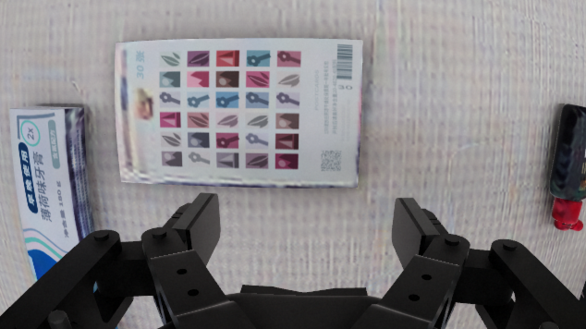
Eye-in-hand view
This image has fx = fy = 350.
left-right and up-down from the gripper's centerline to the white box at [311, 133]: 0.2 centimeters right and 1.9 centimeters up
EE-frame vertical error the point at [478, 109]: 3.2 centimeters up
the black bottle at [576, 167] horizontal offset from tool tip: 21.5 centimeters right
